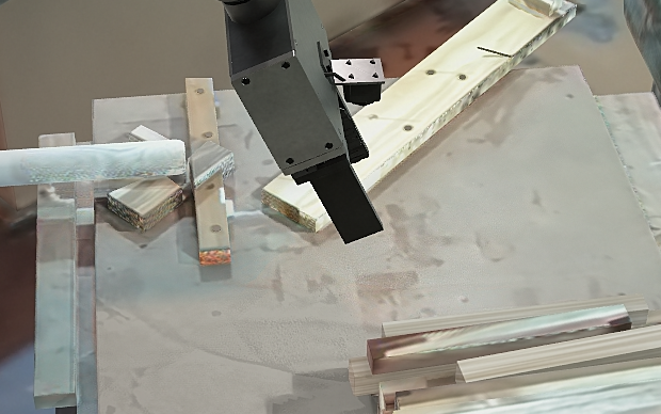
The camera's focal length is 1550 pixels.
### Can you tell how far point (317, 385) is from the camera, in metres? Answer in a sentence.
Relative to the camera, point (317, 385) sits at a depth of 1.21 metres.

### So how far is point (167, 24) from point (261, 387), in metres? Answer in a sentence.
As the crow flies, point (167, 24) to point (261, 387) is 1.40 metres.

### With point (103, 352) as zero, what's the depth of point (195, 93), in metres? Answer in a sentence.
The difference in camera distance, point (195, 93) minus point (103, 352), is 0.23 metres.

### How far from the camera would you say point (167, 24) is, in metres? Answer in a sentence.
Relative to the camera, point (167, 24) sits at a depth of 2.51 metres.

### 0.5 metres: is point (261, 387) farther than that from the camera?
Yes

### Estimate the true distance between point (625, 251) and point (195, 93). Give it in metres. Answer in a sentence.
Going straight from point (625, 251) to point (195, 93) covers 0.43 metres.

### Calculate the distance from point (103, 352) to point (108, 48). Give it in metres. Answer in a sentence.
Going straight from point (103, 352) to point (108, 48) covers 1.28 metres.

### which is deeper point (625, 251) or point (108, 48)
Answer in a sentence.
In this photo, of point (625, 251) and point (108, 48), the more distant one is point (108, 48).

